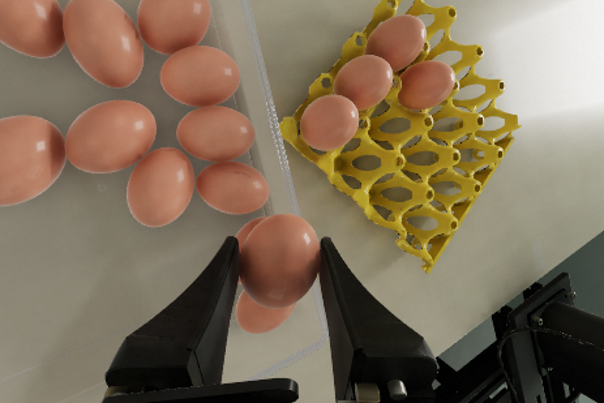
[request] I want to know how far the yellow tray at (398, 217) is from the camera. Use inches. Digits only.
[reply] 9.6
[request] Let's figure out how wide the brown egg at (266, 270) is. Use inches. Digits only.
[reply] 1.6
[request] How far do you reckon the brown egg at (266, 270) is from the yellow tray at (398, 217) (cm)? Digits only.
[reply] 17.4
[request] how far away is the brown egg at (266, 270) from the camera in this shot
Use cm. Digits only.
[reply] 11.6
